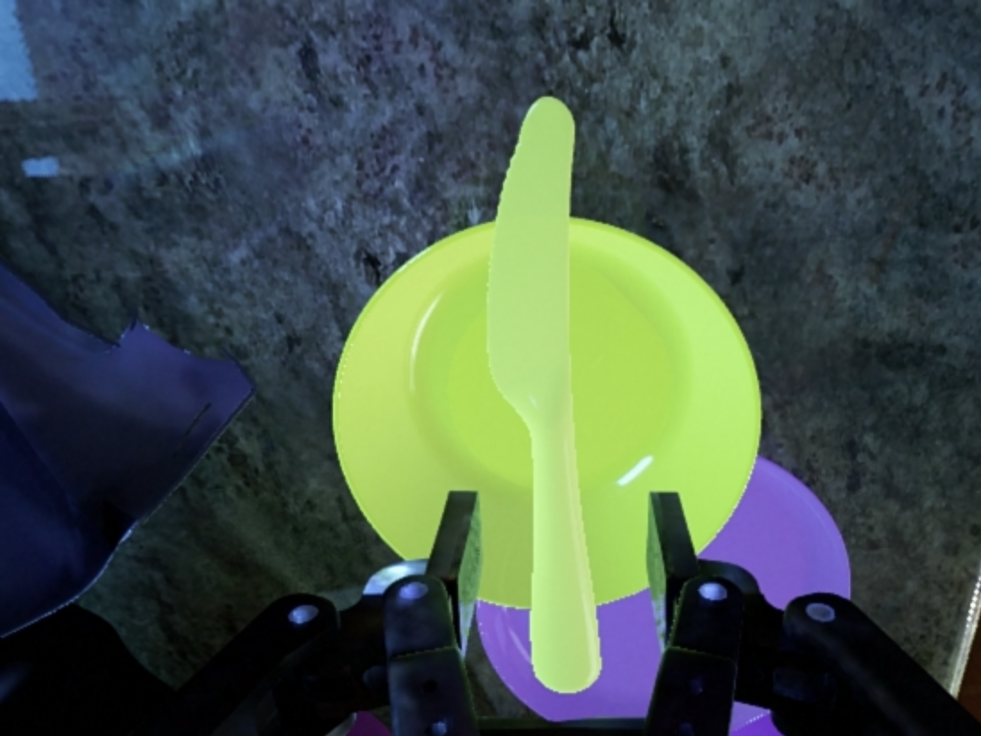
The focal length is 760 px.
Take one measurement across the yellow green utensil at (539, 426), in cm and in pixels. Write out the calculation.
Actual span: about 16.6 cm
Opposite edges: (524, 118), (553, 691)
Span in pixels = sqrt((553 - 524)^2 + (691 - 118)^2) = 574 px
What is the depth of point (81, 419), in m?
0.340
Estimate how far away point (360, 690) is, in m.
0.140
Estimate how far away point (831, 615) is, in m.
0.136
